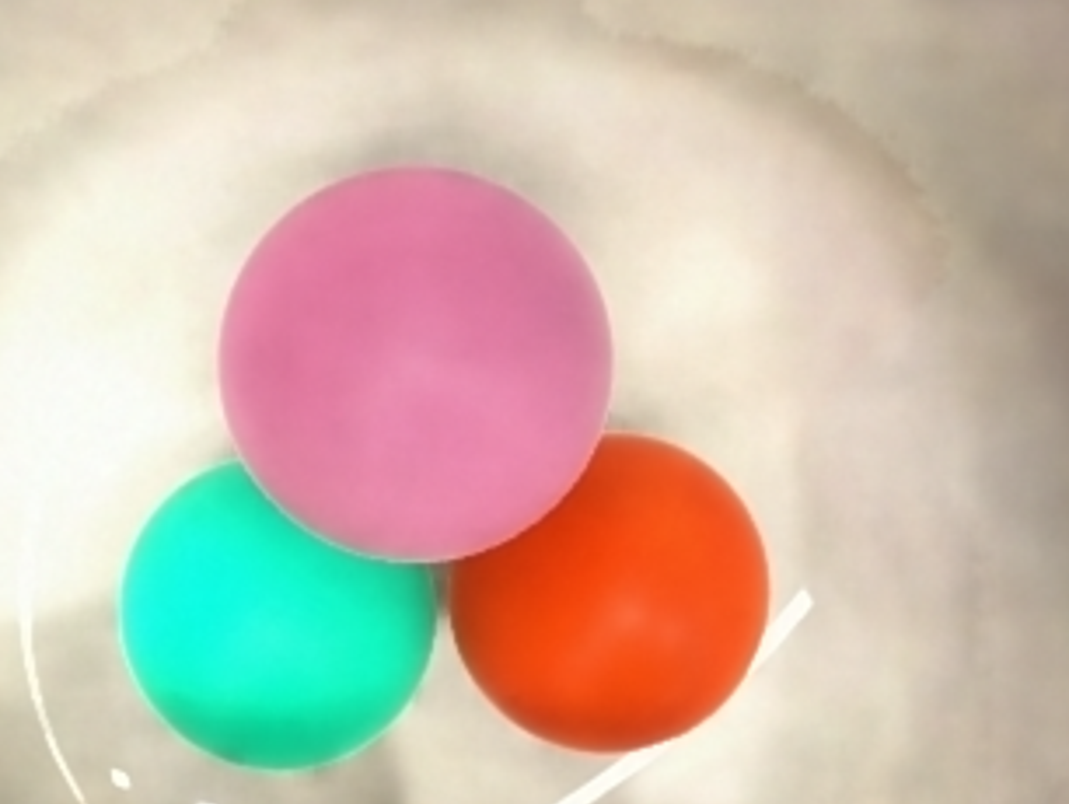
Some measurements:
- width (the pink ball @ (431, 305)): 0.04m
